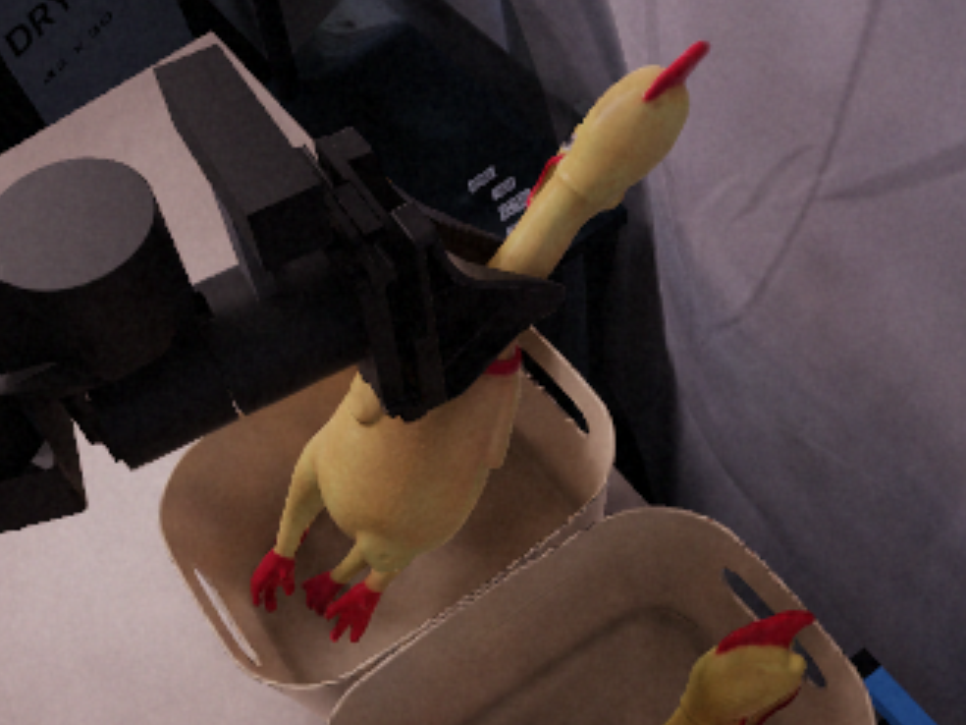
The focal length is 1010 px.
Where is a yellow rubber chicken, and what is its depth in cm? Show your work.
Location: (428, 502)
Edges: (321, 427), (464, 520)
Size in the image = √((464 − 321)² + (520 − 427)²) = 171 px
True size ≈ 8.5 cm
Distance = focal length × true size / size in the image = 1010 × 8.5 / 171 = 50.2 cm
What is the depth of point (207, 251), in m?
0.866
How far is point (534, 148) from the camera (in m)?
1.023
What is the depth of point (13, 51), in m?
1.382
